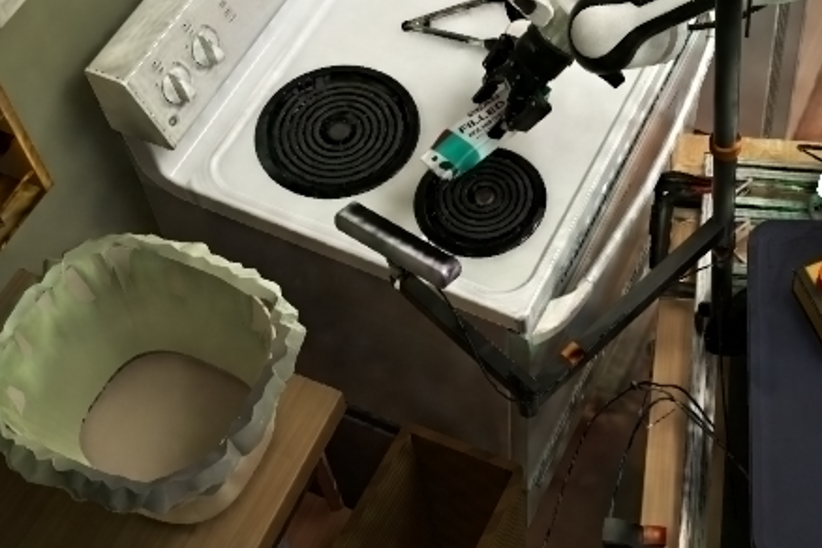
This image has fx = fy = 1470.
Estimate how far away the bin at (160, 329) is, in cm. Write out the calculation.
Actual size ≈ 32.9 cm
Edge pixels: (90, 499), (176, 242)
Size in pixels = √((176 − 90)² + (499 − 242)²) = 271 px
Distance = focal length × actual size / size in pixels = 1470 × 32.9 / 271 = 178.5 cm
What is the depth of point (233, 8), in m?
2.12
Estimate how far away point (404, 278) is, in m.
1.85
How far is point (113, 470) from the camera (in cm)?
188.0
